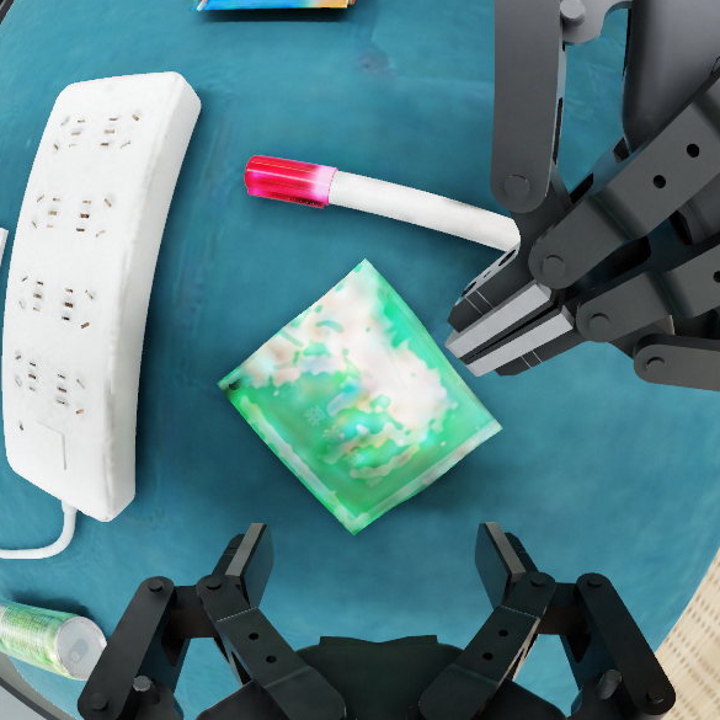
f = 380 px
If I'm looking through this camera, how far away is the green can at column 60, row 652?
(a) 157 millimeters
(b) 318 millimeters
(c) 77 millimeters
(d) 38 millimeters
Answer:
(a)
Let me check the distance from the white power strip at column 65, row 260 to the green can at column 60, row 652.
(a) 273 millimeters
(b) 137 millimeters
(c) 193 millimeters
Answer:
(a)
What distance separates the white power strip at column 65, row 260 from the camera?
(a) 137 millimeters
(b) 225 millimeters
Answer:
(a)
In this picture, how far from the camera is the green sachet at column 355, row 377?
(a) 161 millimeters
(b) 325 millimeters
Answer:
(a)
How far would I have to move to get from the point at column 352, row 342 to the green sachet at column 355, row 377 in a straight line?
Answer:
15 millimeters.
